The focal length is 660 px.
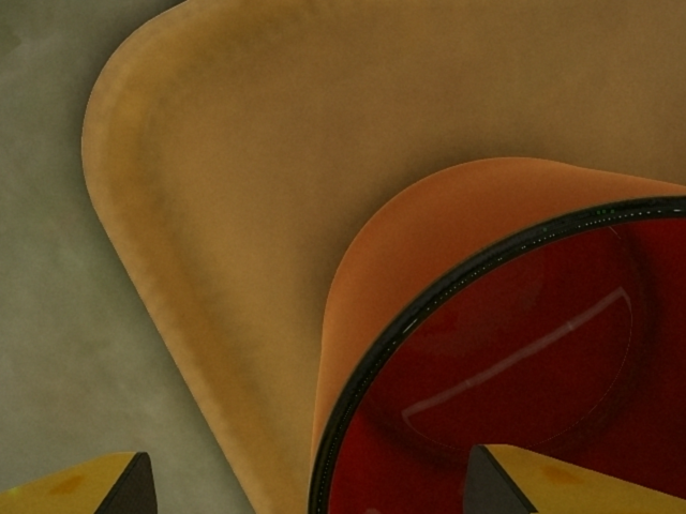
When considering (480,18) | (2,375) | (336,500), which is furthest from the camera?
(2,375)

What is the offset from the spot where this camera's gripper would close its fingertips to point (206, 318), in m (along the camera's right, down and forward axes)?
(-0.029, -0.016, 0.071)

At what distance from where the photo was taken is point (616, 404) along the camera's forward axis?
168mm

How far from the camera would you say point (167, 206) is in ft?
0.53

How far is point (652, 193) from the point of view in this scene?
80mm

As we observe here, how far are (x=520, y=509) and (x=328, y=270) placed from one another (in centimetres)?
9.9

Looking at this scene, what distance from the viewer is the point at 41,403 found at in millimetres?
177

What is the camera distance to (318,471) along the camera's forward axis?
0.08 m

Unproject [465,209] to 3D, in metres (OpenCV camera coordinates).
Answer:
(0.018, -0.007, 0.101)

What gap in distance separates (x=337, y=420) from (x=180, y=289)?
0.09 metres

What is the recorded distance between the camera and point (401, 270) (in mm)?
94

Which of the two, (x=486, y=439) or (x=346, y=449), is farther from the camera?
(x=486, y=439)

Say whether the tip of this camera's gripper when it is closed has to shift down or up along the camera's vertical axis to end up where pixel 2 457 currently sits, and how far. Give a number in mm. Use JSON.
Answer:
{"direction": "down", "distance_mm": 24}

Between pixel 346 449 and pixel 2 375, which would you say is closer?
pixel 346 449

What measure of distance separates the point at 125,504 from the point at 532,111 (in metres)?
0.12

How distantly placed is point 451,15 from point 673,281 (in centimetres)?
7.8

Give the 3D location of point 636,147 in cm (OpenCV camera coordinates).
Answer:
(7.1, -2.7, 16.2)

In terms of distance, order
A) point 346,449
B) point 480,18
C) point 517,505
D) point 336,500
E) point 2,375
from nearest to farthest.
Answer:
1. point 517,505
2. point 336,500
3. point 346,449
4. point 480,18
5. point 2,375

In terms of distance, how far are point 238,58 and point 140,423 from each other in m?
0.10

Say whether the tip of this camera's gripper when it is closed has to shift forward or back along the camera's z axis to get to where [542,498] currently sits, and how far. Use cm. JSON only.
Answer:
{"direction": "back", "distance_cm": 1.9}

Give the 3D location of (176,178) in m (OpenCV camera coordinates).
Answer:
(-0.041, -0.019, 0.160)

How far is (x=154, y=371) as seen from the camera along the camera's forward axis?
175 mm

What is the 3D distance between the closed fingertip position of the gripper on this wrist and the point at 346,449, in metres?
0.04

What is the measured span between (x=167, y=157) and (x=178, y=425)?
0.07 metres

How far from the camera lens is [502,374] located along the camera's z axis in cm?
16.6

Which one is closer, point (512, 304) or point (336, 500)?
point (336, 500)

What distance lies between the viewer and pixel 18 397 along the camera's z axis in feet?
0.58
